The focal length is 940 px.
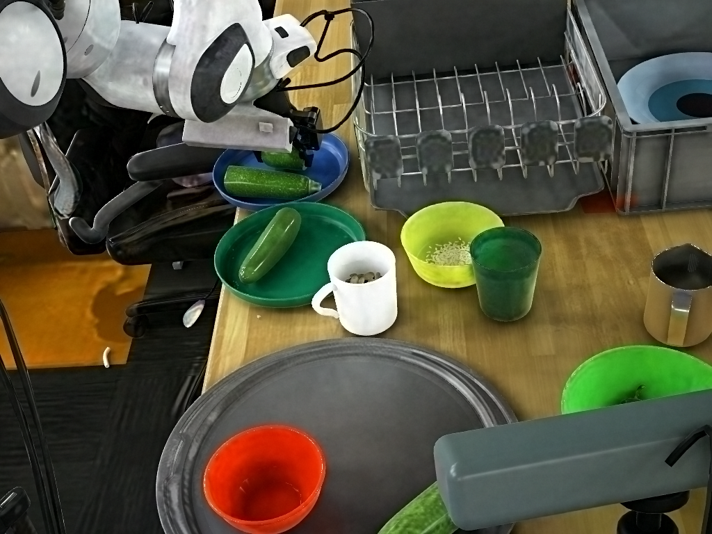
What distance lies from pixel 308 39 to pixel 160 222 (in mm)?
685

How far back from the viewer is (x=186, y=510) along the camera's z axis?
882 millimetres

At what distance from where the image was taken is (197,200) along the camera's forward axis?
1.80 m

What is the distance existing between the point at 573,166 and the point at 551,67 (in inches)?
10.01

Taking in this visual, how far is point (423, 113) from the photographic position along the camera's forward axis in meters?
1.32

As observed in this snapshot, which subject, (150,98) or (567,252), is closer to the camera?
(150,98)

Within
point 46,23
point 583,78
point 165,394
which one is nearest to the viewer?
point 46,23

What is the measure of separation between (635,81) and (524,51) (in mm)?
164

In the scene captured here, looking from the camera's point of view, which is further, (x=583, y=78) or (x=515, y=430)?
(x=583, y=78)

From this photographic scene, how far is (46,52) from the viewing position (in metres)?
0.63

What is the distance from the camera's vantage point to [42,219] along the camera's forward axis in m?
2.55

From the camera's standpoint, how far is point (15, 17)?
60.9cm

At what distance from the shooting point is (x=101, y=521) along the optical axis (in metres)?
1.81

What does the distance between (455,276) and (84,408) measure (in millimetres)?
1248

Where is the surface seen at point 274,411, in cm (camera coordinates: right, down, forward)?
(-8.4, 14.9, 96.9)

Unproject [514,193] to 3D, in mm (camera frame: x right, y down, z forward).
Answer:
(198, -91, 1172)

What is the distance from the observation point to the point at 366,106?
4.402 ft

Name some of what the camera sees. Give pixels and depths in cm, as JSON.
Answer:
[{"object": "white mug", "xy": [357, 300], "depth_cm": 100.0}, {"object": "dark green cup", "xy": [495, 252], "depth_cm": 104.5}, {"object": "zucchini", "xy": [283, 181], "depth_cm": 122.7}, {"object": "red bowl", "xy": [261, 465], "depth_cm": 89.6}, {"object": "grey dish rack", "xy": [427, 155], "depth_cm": 111.0}, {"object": "yellow bowl", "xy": [463, 217], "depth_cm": 113.8}]
